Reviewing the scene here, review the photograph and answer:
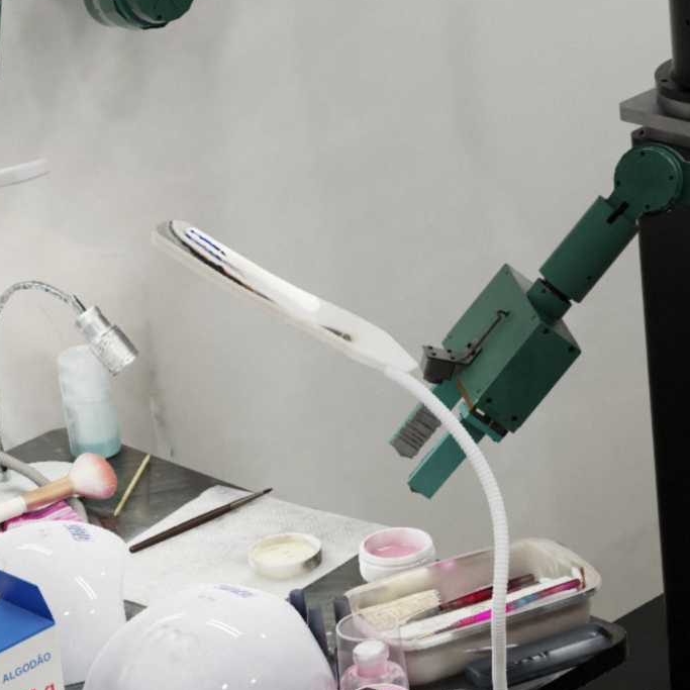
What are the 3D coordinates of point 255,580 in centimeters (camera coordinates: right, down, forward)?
(-7.6, 20.0, 297.0)

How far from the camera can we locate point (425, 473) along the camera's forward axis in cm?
283.7

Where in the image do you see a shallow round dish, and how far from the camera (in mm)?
[290, 549], 3005 mm

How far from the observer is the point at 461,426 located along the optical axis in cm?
260.1

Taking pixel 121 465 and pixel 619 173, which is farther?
pixel 121 465

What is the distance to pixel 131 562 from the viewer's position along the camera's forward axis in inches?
119.19

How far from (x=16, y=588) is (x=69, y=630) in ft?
0.804

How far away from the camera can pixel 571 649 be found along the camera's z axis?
2.781 meters

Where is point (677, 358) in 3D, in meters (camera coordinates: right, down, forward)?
(0.309, 0.012, 3.252)

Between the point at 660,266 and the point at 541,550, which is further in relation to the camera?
the point at 660,266

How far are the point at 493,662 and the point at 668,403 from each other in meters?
0.695

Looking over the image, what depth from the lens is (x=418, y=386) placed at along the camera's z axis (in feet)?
8.544

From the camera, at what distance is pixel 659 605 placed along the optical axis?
11.920ft

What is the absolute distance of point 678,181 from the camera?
2.832 metres

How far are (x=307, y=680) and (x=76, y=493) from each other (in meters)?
0.467

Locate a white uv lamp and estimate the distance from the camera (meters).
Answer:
(152, 685), 2.697 meters

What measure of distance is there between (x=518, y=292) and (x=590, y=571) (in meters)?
0.234

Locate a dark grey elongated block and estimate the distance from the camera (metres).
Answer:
[551,645], 2.788 metres

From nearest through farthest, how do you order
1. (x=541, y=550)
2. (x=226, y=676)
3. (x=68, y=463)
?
(x=226, y=676)
(x=541, y=550)
(x=68, y=463)

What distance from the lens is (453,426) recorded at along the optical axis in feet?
8.526

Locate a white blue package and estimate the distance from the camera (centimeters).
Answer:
(21,657), 256.4 centimeters
